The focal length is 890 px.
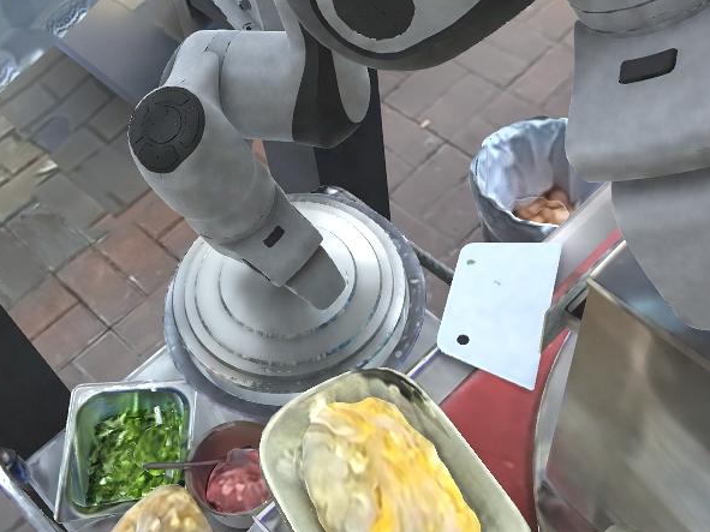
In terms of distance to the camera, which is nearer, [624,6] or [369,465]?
[624,6]

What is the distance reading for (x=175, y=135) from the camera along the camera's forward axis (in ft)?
2.334

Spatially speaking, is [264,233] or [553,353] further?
[264,233]

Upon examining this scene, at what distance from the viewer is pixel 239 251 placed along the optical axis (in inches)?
32.28

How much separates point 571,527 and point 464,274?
0.249m

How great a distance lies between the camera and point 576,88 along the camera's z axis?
333 millimetres

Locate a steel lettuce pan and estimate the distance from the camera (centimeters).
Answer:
(109, 398), 109.6 centimeters

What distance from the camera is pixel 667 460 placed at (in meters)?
0.489

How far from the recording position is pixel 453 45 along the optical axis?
1.099 feet

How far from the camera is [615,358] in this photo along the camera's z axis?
18.06 inches

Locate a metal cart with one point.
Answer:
(0, 467)

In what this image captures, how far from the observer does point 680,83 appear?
298 mm

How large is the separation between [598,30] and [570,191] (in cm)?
142.1

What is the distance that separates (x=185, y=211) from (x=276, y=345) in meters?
0.235

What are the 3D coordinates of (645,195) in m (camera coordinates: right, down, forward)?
(0.105, -0.026, 0.323)

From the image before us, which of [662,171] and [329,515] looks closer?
[662,171]

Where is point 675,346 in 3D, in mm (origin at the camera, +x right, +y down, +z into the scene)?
(145, 36, 403)

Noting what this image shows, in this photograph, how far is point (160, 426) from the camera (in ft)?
3.535

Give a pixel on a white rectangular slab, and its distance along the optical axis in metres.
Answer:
(505, 304), 0.782 metres

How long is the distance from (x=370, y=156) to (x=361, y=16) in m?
1.130
